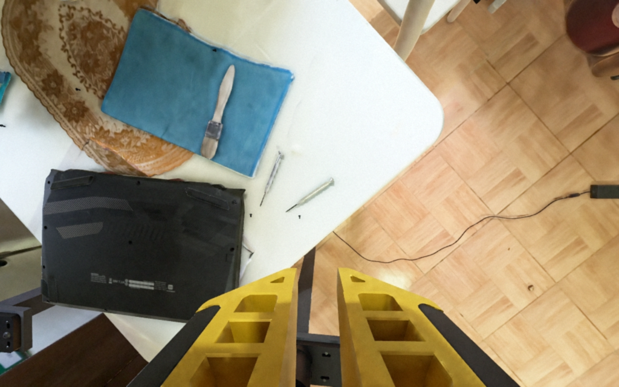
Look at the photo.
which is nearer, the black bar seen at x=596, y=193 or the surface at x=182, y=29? The surface at x=182, y=29.
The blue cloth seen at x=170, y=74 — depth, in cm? Depth: 37 centimeters.
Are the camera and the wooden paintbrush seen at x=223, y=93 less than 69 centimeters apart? yes
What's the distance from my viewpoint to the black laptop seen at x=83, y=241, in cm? 38 centimeters or so.
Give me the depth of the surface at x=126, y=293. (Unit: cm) I'd say 37 centimeters.
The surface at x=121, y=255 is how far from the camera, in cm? Maybe 37 centimeters.
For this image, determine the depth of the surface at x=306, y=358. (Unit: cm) The depth is 35 centimeters.
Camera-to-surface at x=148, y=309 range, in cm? Roughly 37 centimeters.
